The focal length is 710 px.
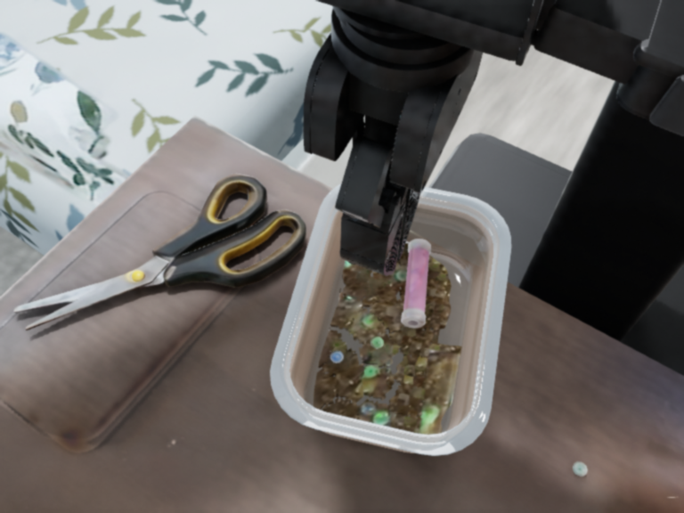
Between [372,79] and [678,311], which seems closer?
[372,79]

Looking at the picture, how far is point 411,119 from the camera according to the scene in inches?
10.28

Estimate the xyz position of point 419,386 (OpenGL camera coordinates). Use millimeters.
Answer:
(44, -74, -399)

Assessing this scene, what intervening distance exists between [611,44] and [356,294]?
237 mm

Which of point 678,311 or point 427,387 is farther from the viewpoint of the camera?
point 678,311

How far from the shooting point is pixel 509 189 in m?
1.168

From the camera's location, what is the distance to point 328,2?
0.831ft

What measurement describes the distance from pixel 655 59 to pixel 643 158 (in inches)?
19.65

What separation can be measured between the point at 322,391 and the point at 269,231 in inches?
4.52

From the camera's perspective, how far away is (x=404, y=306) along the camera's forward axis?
415mm

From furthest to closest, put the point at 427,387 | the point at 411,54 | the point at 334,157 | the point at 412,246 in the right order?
the point at 412,246 → the point at 427,387 → the point at 334,157 → the point at 411,54

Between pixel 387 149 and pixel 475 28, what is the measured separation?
0.228 ft

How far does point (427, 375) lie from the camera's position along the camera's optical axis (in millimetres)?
403

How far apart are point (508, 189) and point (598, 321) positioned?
0.329 m

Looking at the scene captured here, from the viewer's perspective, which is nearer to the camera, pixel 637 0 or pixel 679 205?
pixel 637 0

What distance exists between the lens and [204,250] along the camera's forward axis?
0.442 metres

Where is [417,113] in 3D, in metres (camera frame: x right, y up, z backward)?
(0.028, 0.053, -0.260)

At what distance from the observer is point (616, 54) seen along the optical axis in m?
0.227

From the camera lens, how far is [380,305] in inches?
16.78

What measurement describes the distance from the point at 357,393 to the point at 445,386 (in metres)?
0.050

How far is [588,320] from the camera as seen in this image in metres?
0.917

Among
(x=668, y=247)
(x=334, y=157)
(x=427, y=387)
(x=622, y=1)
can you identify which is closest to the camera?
(x=622, y=1)

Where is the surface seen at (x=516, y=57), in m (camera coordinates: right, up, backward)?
(0.059, 0.067, -0.239)
